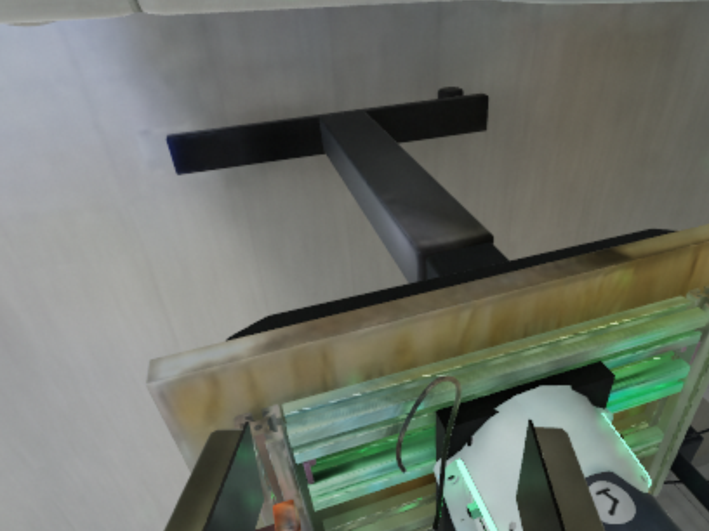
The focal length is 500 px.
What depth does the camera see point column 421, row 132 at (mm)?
1061 millimeters.
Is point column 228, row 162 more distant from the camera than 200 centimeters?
No.
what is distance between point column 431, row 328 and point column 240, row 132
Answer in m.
0.690 meters.
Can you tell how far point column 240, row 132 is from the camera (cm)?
98.0 centimeters.
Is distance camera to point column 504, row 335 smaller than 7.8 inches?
No.
